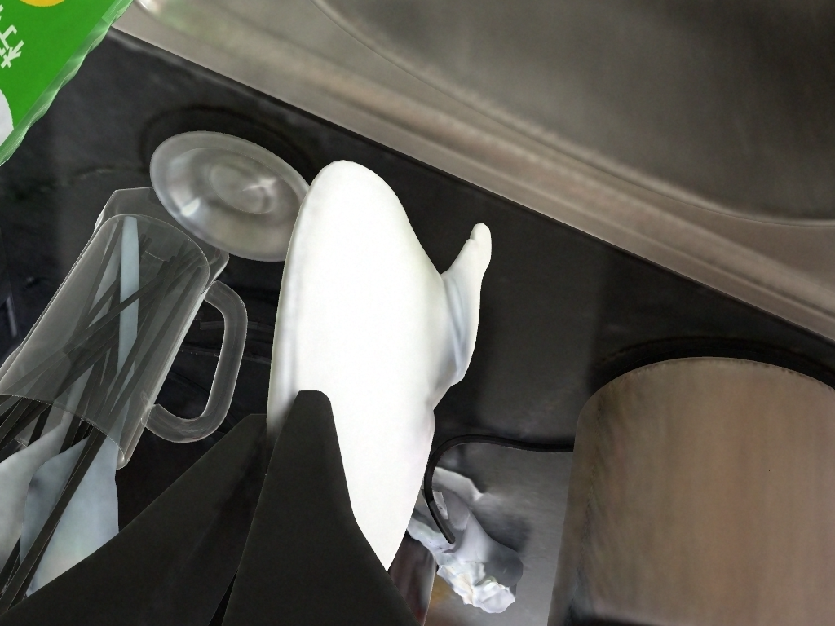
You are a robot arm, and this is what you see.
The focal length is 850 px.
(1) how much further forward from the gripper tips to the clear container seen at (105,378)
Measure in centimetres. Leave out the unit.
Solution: 23
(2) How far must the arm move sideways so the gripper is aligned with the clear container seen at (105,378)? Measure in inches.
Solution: 5 left
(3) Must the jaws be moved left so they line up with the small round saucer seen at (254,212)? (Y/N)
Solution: Y
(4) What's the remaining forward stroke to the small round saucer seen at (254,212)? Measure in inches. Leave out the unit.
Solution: 12
